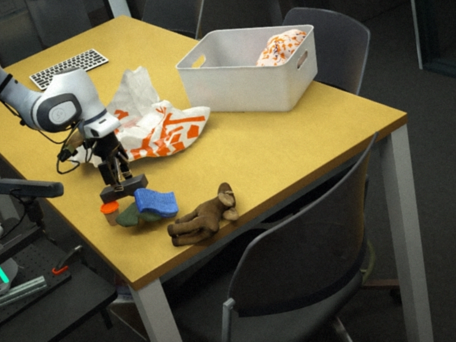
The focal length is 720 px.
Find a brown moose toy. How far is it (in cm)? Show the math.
Location: (205, 212)
Edge pixels: (173, 245), (234, 197)
Apparent span = sqrt((234 - 173)**2 + (245 - 197)**2) = 78 px
Real span ~ 19.5 cm
Depth = focal length * real span / apparent span = 720 * 19.5 / 78 = 180.0 cm
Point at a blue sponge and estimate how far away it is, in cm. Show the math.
Location: (143, 197)
Edge pixels: (134, 200), (177, 205)
Apparent span = sqrt((177 - 134)**2 + (205 - 200)**2) = 43 px
Real span ~ 11.5 cm
Depth = focal length * real span / apparent span = 720 * 11.5 / 43 = 192.6 cm
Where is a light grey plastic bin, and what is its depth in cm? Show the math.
Location: (226, 49)
Edge pixels: (179, 75), (316, 67)
Apparent span = sqrt((316 - 179)**2 + (75 - 67)**2) = 137 px
Real span ~ 44.8 cm
Depth = focal length * real span / apparent span = 720 * 44.8 / 137 = 235.4 cm
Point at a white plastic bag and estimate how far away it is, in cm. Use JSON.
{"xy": [135, 109], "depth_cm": 240.3}
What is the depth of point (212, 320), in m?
1.882
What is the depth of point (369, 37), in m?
2.210
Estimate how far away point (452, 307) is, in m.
2.714
